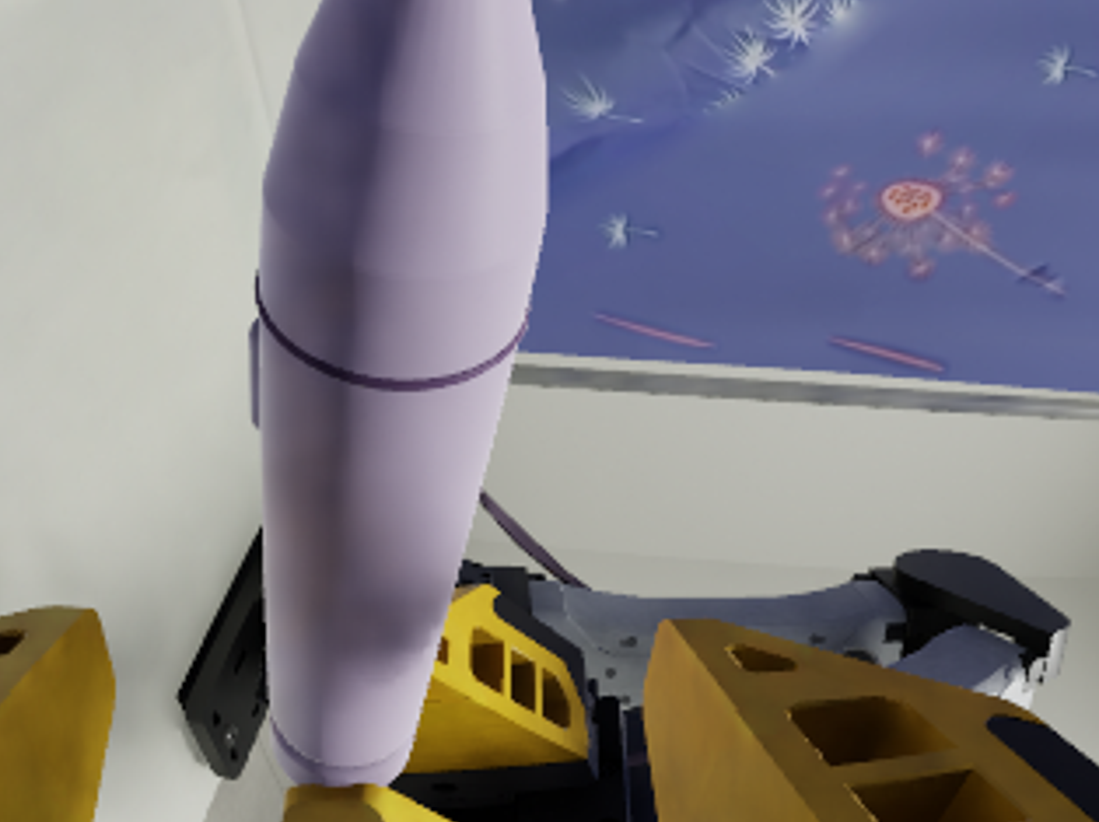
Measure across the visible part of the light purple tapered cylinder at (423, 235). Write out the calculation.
Real size ≈ 2.0 cm
Endpoints: (259, 221), (538, 246)
Apparent size = √((538 - 259)² + (246 - 221)²) = 280 px
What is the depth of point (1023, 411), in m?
0.775
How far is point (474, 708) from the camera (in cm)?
15.7
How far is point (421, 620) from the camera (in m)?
0.098
